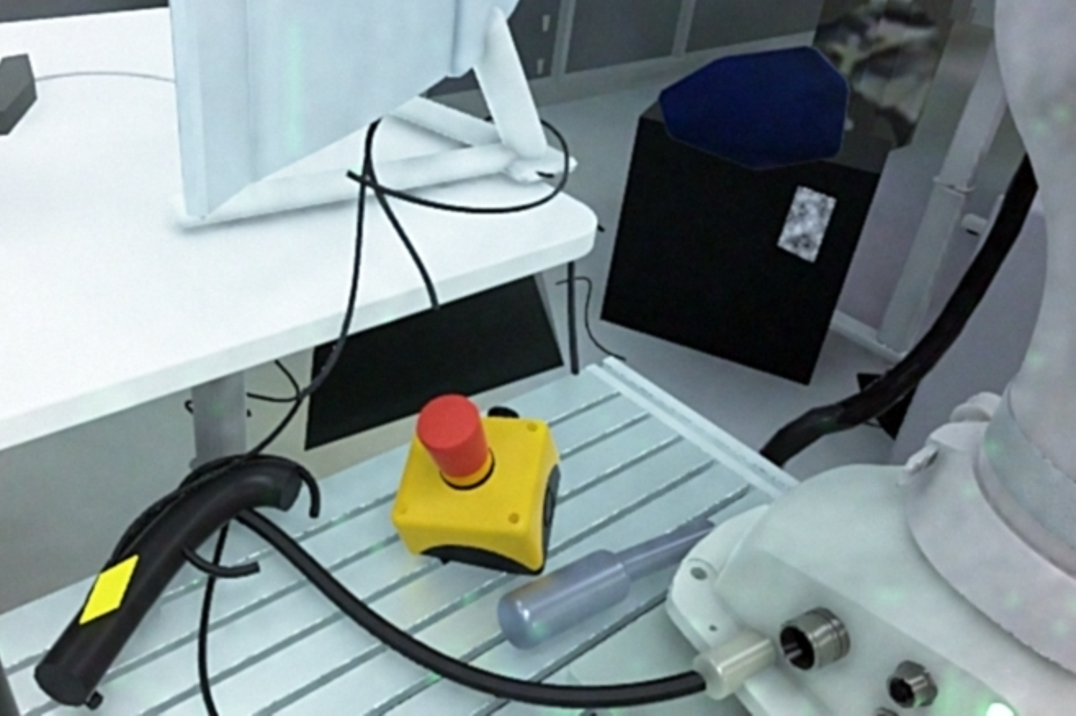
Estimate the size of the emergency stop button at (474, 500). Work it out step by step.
Physical span ~ 9.7 cm
Opposite edges: (464, 563), (491, 407)
Span in pixels = sqrt((491 - 464)**2 + (563 - 407)**2) = 158 px
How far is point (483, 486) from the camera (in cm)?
51.7
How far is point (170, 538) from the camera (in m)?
0.496
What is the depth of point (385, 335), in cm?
77.9
